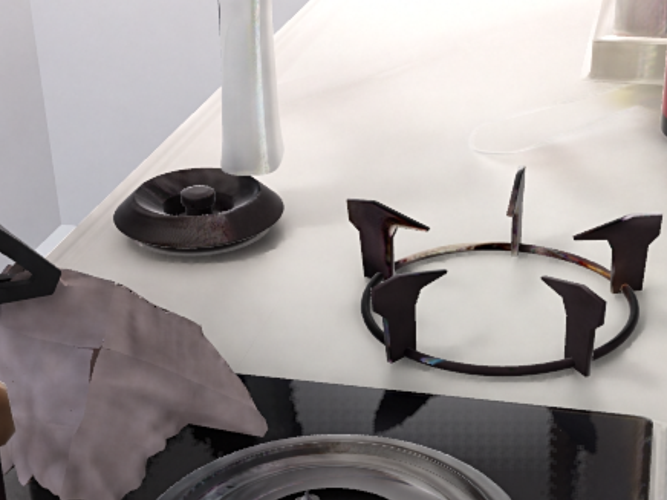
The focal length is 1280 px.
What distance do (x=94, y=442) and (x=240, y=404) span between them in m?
0.090

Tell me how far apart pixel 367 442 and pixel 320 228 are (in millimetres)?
332

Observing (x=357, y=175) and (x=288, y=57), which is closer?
(x=357, y=175)

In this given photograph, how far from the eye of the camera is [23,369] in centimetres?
69.8

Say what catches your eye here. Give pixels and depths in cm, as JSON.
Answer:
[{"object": "white spray bottle", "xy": [244, 144], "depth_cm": 101.4}, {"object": "metal pot support", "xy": [580, 306], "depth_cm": 81.4}, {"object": "pink cloth", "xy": [103, 383], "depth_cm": 69.3}]

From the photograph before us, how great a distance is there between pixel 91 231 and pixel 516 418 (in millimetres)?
432

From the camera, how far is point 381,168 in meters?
1.169

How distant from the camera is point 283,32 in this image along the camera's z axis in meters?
1.569

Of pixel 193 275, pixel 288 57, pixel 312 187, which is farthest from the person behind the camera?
pixel 288 57

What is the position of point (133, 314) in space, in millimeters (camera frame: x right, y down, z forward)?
(-111, 36, 714)

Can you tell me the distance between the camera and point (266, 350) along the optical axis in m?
0.876

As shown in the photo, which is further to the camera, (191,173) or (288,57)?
(288,57)

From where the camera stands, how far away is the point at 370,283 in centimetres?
94.5

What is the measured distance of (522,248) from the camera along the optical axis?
999mm

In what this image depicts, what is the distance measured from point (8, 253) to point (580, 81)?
0.856m

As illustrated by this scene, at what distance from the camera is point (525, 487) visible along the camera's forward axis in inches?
28.26

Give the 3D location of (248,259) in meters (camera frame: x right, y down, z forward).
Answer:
(-0.067, 0.007, 1.007)

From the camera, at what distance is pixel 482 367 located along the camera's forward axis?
833 mm
